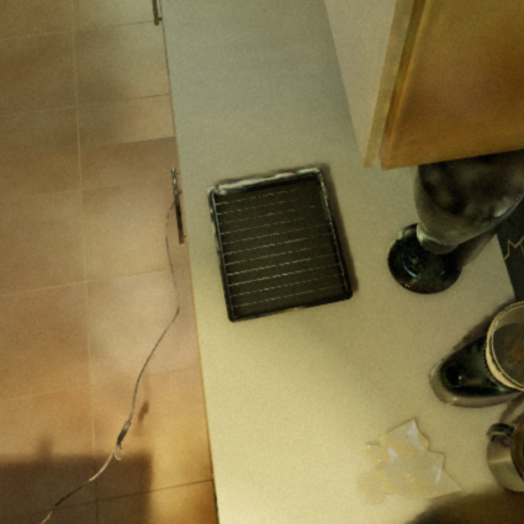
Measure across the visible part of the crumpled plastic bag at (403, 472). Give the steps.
True span ≈ 16.5 cm
Edges: (360, 496), (439, 453)
Apparent span = √((439 − 360)² + (496 − 453)²) = 90 px
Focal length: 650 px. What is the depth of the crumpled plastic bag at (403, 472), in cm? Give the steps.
Distance from the camera = focal length × true span ÷ apparent span = 650 × 16.5 ÷ 90 = 119.2 cm
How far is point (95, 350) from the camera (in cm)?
218.0
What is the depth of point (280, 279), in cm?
132.5
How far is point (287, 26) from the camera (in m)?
1.55
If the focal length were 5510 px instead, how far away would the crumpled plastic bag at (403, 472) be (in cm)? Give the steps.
Distance from the camera = focal length × true span ÷ apparent span = 5510 × 16.5 ÷ 90 = 1010.2 cm
